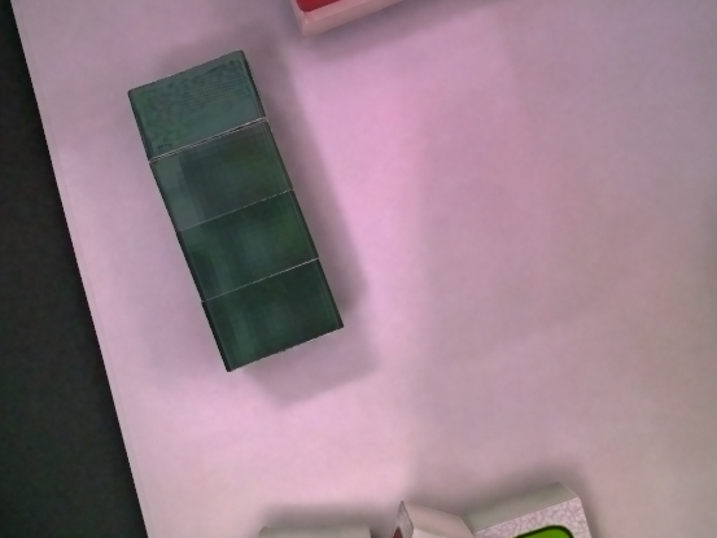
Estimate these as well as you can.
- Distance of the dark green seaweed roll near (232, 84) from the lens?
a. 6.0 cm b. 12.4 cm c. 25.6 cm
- c
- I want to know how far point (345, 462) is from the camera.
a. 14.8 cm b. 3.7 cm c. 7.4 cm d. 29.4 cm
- d
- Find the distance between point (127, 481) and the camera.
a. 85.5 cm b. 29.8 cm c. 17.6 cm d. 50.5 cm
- b
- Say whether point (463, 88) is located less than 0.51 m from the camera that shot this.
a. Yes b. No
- a
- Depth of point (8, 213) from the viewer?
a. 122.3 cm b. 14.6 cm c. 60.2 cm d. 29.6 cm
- d
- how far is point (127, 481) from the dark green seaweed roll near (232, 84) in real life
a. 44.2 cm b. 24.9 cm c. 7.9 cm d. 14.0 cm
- d
